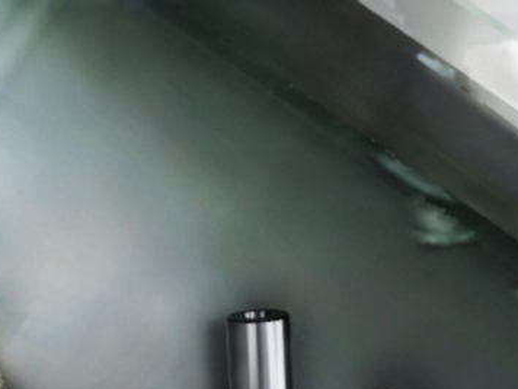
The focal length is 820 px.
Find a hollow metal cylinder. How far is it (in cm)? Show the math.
Position in the image: (271, 341)
Endpoints: (228, 368), (292, 364)
Apparent size = √((292 - 228)² + (368 - 364)²) = 64 px
Real size ≈ 1.5 cm
Depth = focal length × real size / apparent size = 820 × 1.5 / 64 = 19.2 cm
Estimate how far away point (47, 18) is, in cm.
19.8
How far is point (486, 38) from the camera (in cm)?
14.0
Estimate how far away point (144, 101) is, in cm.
20.1
